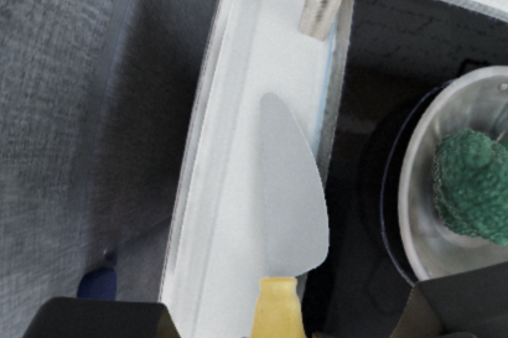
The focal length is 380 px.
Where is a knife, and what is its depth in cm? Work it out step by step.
Position in the image: (297, 185)
Edges: (266, 228), (328, 231)
Size in the image = sqrt((328 - 266)^2 + (231 - 228)^2) = 62 px
Physical size ≈ 2.4 cm
Depth = focal length * physical size / size in the image = 380 * 2.4 / 62 = 14.7 cm
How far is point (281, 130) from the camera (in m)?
0.152
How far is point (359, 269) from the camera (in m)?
0.147
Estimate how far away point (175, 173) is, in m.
0.483
